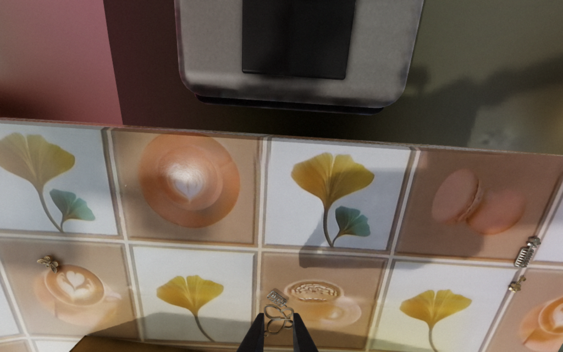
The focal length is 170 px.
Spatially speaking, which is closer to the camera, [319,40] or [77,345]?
[77,345]

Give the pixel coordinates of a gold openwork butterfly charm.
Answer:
(276, 318)

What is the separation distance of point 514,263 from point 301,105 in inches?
16.17

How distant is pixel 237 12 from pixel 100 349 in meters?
0.48

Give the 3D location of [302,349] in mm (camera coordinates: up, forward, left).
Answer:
(-69, 69, -8)

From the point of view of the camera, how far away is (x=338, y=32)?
314 mm

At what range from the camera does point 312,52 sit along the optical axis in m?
0.32

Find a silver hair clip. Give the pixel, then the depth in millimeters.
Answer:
[537, 242], 126 millimeters

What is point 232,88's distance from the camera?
354mm

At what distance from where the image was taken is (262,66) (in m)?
0.33

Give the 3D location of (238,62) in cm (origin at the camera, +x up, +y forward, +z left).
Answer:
(21.7, 33.3, 8.1)

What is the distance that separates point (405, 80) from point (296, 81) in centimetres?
21.9

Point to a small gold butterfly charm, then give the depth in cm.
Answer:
(54, 263), 13.5 cm

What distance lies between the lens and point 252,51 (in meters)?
0.32

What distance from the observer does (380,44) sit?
12.77 inches

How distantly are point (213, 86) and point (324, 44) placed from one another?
0.747 ft

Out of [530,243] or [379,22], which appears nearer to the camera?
[530,243]

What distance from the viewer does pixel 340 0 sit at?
0.993 ft

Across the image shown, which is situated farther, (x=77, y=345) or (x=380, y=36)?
(x=380, y=36)

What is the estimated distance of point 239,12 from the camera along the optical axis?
313 mm
